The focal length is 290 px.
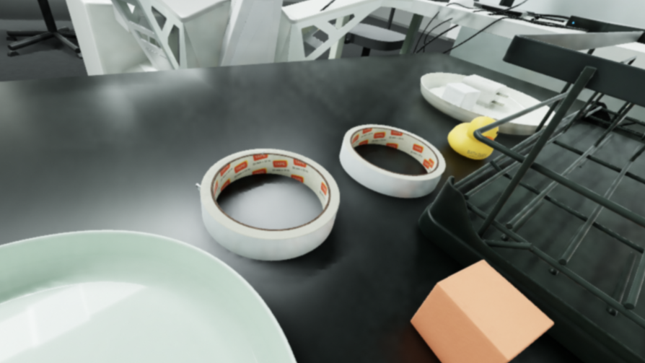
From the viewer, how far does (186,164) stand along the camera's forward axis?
0.733 feet

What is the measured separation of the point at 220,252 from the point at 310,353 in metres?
0.072

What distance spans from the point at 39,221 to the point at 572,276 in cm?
29.3

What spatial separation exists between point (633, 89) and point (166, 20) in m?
0.523

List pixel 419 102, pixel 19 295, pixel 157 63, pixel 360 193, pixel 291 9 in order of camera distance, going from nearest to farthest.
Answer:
pixel 19 295 < pixel 360 193 < pixel 419 102 < pixel 157 63 < pixel 291 9

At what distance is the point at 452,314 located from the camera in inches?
5.19

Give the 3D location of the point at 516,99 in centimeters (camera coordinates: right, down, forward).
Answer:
(30.5, -13.2, 47.9)

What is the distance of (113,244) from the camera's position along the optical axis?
0.140 metres

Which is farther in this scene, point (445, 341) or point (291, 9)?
point (291, 9)

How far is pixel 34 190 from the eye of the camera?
175 mm

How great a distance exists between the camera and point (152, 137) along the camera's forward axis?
0.243 meters

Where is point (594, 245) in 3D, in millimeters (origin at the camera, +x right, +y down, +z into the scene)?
(188, 44, 217)

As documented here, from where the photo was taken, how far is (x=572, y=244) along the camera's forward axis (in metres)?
0.173

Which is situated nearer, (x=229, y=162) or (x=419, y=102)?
(x=229, y=162)

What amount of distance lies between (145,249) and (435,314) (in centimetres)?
14.4

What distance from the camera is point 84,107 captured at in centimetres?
26.1

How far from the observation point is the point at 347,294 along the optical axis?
162 mm
